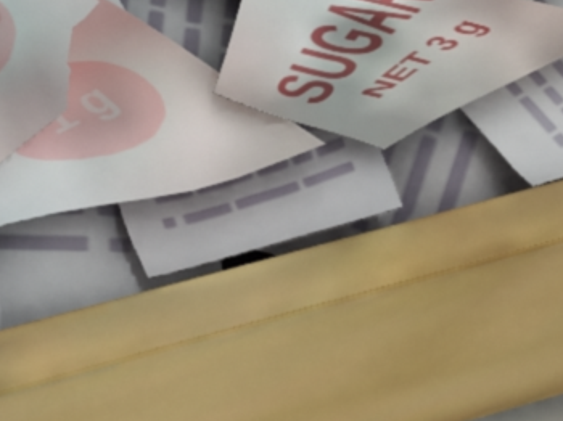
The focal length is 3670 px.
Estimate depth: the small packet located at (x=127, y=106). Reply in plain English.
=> Close to 449 mm.
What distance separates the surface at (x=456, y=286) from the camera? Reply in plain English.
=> Its depth is about 453 mm.
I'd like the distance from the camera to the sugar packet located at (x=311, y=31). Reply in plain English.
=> Its depth is about 455 mm.
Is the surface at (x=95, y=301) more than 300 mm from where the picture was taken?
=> Yes
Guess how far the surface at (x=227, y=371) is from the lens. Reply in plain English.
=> Maybe 452 mm.
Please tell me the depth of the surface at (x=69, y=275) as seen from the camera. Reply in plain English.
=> Approximately 447 mm.
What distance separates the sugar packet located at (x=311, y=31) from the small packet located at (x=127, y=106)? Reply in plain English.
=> About 25 mm apart.
